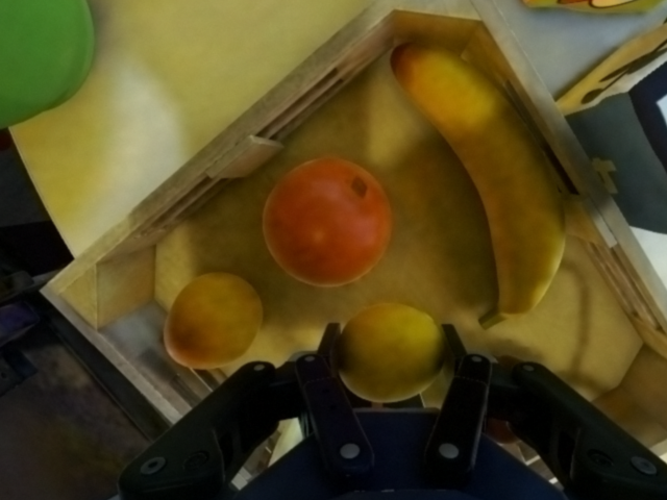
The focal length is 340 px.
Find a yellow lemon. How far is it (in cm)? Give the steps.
Position in the image: (410, 352)
Endpoints: (337, 352), (443, 352)
Size in pixels = 443 - 337 = 106 px
Real size ≈ 5.2 cm
Distance = focal length * real size / size in pixels = 340 * 5.2 / 106 = 16.7 cm
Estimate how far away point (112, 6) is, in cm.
20.7
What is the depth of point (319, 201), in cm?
16.2
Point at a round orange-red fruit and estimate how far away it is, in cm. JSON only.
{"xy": [314, 226], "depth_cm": 16.1}
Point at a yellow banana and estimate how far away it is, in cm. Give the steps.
Position in the image: (471, 104)
Endpoints: (447, 50), (535, 305)
Size in pixels = sqrt((535 - 447)^2 + (305 - 50)^2) = 270 px
Real size ≈ 15.2 cm
Distance = focal length * real size / size in pixels = 340 * 15.2 / 270 = 19.1 cm
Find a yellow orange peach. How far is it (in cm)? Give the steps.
Position in the image: (197, 340)
Endpoints: (174, 302), (253, 342)
Size in pixels = sqrt((253 - 174)^2 + (342 - 302)^2) = 89 px
Real size ≈ 5.0 cm
Distance = focal length * real size / size in pixels = 340 * 5.0 / 89 = 19.1 cm
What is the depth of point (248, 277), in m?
0.239
